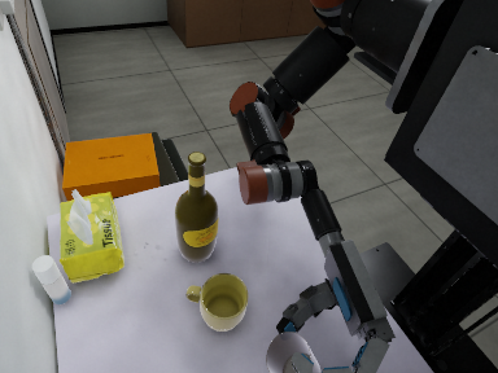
Along the viewing direction, how far away is the yellow mug @ (226, 312) in meters? Return JSON. -> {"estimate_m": 0.647}
Any idea how wide the yellow mug @ (226, 312) is in meters? Return JSON. -> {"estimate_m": 0.089}
Let me know the depth of the tissue @ (78, 207). Use meters. Return JSON. -> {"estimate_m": 0.615}
